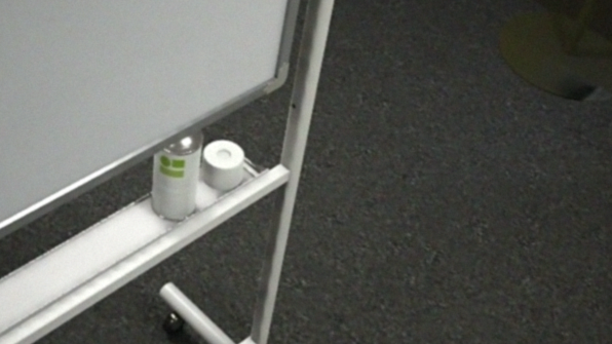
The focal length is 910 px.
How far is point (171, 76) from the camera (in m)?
1.047
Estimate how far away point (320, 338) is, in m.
2.013
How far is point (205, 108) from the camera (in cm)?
113.8
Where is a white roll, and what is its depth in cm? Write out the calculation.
Position in the image: (223, 176)
Edges: (222, 140), (222, 189)
Size in the image = 189 - 140 = 49 px
Real size ≈ 7.4 cm
Depth = focal length * real size / size in the image = 910 * 7.4 / 49 = 137.4 cm
